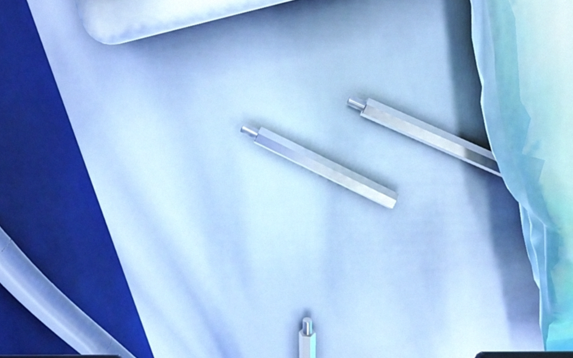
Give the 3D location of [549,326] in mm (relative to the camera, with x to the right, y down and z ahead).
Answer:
(65, 36, 133)

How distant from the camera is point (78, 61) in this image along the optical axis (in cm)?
15.8

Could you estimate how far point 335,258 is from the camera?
17.3 centimetres

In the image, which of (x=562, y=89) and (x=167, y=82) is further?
(x=167, y=82)

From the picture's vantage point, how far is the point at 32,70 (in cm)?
15.1

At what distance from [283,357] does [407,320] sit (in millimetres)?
45

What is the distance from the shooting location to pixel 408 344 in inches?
7.15

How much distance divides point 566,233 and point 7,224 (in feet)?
0.421

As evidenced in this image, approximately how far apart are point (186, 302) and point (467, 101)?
0.112m

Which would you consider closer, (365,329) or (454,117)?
(454,117)

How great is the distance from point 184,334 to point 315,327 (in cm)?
4.7

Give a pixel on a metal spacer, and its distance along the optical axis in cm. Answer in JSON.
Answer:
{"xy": [304, 350], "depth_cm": 18.1}

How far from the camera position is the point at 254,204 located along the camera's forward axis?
16.9 centimetres

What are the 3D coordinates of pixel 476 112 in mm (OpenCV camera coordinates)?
(53, -19, 150)

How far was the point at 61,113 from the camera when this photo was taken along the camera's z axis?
0.163 metres

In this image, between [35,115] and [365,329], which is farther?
[365,329]

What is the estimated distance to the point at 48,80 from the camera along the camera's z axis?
0.158 meters

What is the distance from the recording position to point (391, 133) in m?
0.155
